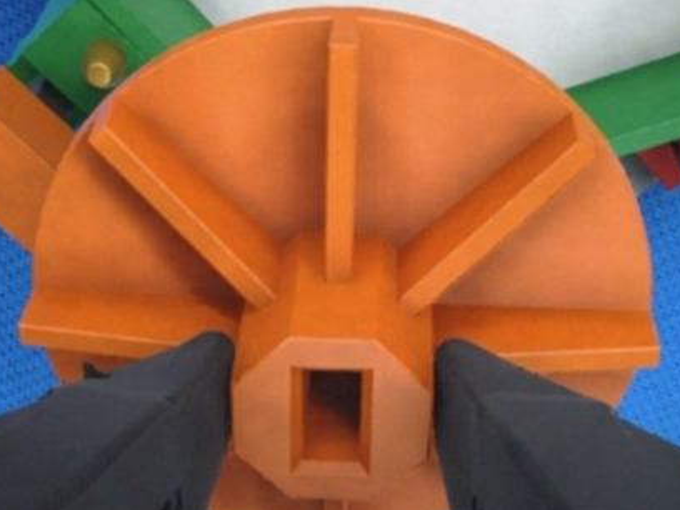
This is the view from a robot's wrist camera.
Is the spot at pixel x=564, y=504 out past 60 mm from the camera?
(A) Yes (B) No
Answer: A
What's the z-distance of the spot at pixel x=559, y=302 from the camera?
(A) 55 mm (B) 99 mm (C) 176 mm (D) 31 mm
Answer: C
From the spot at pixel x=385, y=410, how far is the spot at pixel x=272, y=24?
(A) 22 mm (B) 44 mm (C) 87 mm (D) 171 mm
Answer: B
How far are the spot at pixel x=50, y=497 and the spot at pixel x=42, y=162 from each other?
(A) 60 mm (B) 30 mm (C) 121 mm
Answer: C
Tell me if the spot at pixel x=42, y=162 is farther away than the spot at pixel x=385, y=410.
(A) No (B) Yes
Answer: B
